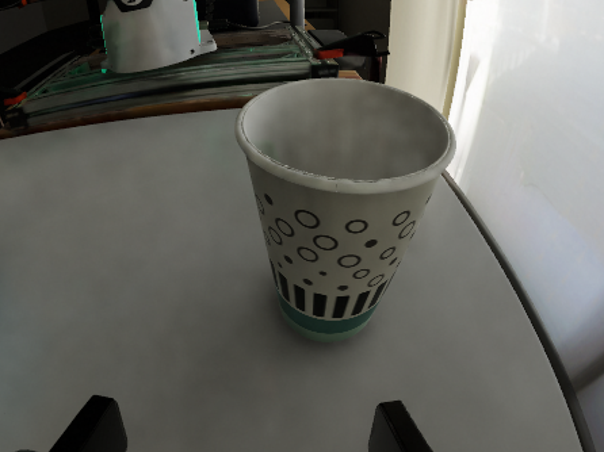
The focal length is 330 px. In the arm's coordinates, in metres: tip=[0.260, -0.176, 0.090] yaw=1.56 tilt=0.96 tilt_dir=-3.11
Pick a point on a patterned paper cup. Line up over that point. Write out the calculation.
Patterned paper cup: pixel (369, 172)
Going straight down, the gripper lands at: (260, 444)
Error right in the picture ≈ 0.060 m
Error up in the picture ≈ 0.112 m
Picture right, in the arm's axes = (cos(yaw), sin(yaw)) = (cos(1.56), sin(1.56)) = (0.011, 1.000)
Picture up, in the arm's axes = (-sin(yaw), cos(yaw)) = (-1.000, 0.011)
Move = error right × picture right + error up × picture up = 0.060 × (0.011, 1.000) + 0.112 × (-1.000, 0.011) = (-0.111, 0.061) m
Target = tip + move = (0.260, -0.176) + (-0.111, 0.061) = (0.149, -0.115) m
Distance to move = √((-0.111)² + 0.061²) = 0.127 m
Already lined up (within 0.02 m)? 0.127 ≥ 0.02, so no
